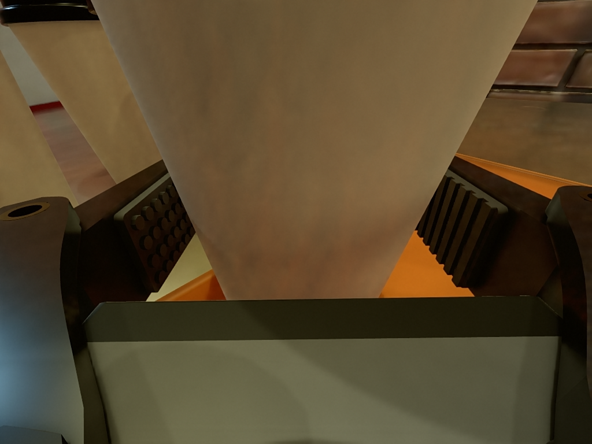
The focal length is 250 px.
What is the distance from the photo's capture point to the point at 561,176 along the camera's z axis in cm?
23.1

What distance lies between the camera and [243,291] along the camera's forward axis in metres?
0.065

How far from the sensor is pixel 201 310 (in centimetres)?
2.8

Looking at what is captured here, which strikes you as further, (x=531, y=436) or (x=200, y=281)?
(x=200, y=281)

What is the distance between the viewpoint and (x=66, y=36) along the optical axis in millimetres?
168

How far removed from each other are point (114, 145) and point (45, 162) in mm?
57

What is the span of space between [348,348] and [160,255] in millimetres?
53

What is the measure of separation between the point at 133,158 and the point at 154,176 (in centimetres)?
20.6

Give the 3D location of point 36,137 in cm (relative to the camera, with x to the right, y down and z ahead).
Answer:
(-17.1, -5.6, 16.4)

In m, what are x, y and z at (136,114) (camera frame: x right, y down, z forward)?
(-0.137, -0.093, 0.214)

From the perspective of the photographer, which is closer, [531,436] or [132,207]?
[531,436]

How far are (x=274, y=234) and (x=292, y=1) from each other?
0.032m

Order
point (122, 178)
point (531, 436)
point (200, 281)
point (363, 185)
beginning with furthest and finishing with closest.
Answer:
point (122, 178) → point (200, 281) → point (363, 185) → point (531, 436)

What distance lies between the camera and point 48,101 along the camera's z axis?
59.3cm

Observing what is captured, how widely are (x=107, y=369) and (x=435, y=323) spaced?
0.032 meters

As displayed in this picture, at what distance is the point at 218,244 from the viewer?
5.5 cm

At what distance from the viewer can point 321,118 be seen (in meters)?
0.031

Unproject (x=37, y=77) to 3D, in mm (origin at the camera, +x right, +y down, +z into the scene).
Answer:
(-589, -330, 566)

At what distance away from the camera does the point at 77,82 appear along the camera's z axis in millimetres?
185

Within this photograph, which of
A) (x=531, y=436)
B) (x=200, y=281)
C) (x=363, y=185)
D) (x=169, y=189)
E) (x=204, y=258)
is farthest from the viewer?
(x=204, y=258)

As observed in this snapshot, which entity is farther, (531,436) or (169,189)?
(169,189)

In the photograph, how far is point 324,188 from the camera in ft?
0.125
